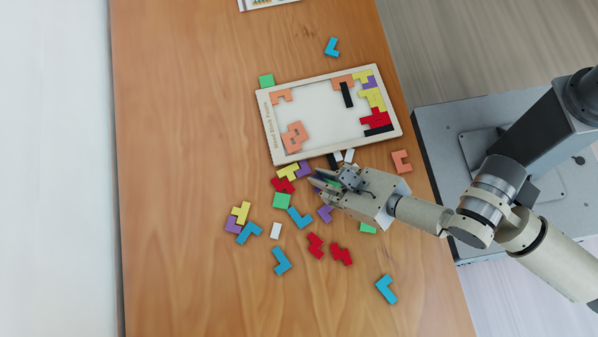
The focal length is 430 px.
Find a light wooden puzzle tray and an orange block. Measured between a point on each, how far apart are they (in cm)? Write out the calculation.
Light wooden puzzle tray: pixel (321, 128), depth ≈ 87.2 cm
Orange block: pixel (277, 94), depth ≈ 89.7 cm
Offset across the image ≈ 11.6 cm
Depth offset = 89.7 - 87.2 = 2.5 cm
Total distance = √(offset across the image² + depth offset²) = √(11.6² + 2.5²) = 11.9 cm
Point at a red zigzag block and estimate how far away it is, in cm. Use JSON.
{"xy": [312, 247], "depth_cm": 78.9}
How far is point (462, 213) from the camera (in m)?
0.565
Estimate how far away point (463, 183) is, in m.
1.295
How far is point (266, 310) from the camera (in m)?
0.757
